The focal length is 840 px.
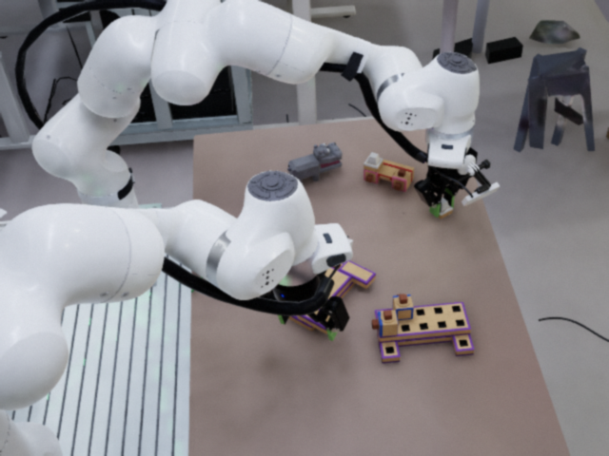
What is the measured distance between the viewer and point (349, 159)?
184.1 centimetres

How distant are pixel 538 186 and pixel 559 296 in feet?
1.72

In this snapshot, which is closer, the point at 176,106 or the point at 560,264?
the point at 560,264

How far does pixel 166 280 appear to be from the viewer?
1.80m

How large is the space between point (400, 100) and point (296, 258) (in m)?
0.41

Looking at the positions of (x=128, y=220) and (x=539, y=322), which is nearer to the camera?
(x=128, y=220)

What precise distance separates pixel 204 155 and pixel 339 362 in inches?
25.38

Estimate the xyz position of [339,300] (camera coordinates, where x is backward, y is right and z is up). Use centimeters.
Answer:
(-129.6, 5.4, -11.2)

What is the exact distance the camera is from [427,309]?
1.49 meters

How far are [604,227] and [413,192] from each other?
53.77 inches

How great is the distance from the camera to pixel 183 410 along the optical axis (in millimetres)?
1560

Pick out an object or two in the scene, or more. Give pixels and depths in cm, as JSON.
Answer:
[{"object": "grey toy animal", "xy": [331, 159], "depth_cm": 176.4}, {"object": "purple-edged wooden block", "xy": [357, 274], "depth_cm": 155.4}, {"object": "stool", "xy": [565, 79], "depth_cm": 280.4}, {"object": "blue-edged wooden block", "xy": [406, 304], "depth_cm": 145.0}, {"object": "wooden toy block assembly", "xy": [401, 180], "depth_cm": 173.7}]

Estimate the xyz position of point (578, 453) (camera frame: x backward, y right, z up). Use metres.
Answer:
(-2.260, 0.737, -0.609)

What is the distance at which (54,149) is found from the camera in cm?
152.6

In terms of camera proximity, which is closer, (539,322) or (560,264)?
(539,322)

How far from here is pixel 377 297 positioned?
5.095 ft

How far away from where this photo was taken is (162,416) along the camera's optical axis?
1553mm

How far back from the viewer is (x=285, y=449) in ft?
4.38
